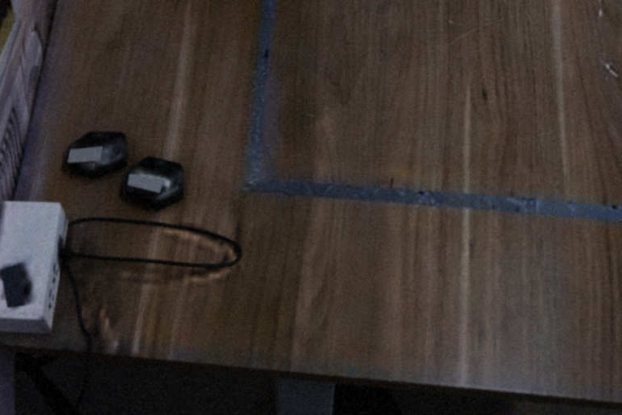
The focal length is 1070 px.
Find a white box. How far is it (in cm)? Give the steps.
Position in the image: (8, 284)
Endpoints: (12, 331), (32, 201)
Apparent size = √((32 - 12)² + (331 - 201)²) = 132 px
True size ≈ 14.5 cm
Depth = focal length × true size / apparent size = 1070 × 14.5 / 132 = 117.5 cm
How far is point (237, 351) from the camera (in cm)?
114.0
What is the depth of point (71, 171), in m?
1.24
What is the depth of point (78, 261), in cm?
120.2
